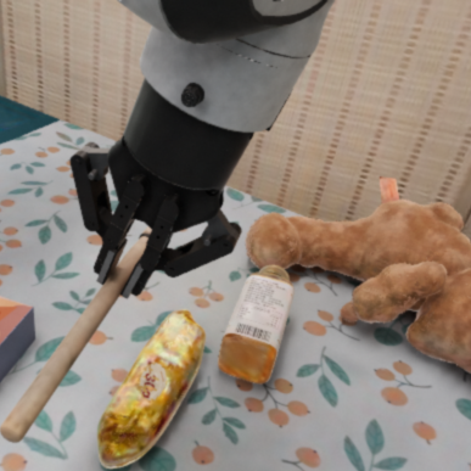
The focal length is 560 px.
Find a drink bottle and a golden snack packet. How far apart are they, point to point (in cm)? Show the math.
Drink bottle: pixel (241, 348), depth ≈ 59.3 cm
Golden snack packet: pixel (158, 387), depth ≈ 54.6 cm
Gap in the image plane ≈ 9.4 cm
Depth gap = 59.3 − 54.6 = 4.7 cm
Straight-line distance = √(gap in the image plane² + depth gap²) = √(9.4² + 4.7²) = 10.5 cm
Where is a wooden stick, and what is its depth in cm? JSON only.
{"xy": [23, 419], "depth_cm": 34.8}
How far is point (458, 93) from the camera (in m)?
0.858
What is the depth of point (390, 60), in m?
0.884
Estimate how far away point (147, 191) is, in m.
0.380
